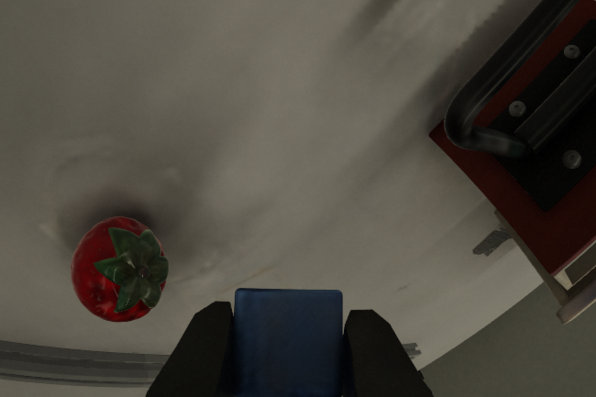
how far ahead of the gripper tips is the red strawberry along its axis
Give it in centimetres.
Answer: 1.4 centimetres
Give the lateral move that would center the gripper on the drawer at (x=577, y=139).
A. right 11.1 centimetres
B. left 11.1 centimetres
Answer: A. right 11.1 centimetres
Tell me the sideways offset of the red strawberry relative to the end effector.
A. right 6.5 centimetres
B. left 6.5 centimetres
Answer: B. left 6.5 centimetres
